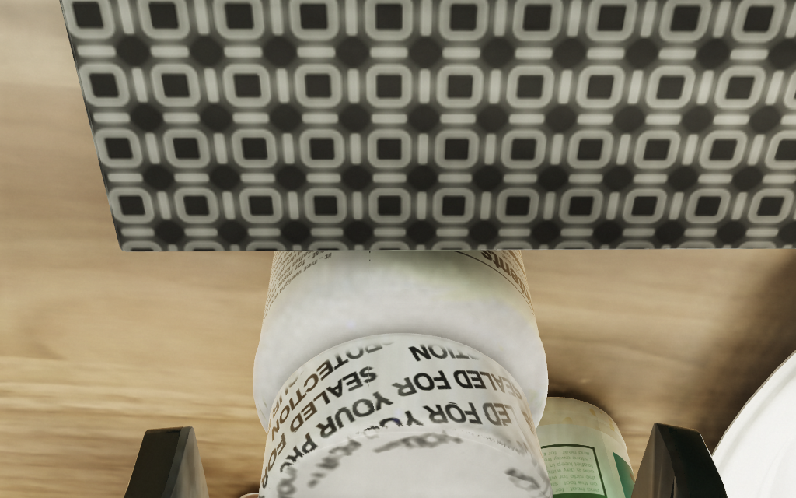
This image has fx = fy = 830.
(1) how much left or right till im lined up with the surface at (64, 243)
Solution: Approximately 7.9 cm left.
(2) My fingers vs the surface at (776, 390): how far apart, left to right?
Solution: Just about 8.4 cm right.
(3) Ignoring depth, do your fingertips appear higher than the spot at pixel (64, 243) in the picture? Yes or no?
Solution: No.
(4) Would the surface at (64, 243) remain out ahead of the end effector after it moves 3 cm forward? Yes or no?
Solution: Yes.
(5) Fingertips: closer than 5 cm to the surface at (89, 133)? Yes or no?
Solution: No.
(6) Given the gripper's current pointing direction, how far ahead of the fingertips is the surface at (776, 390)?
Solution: Around 4.1 cm to go.
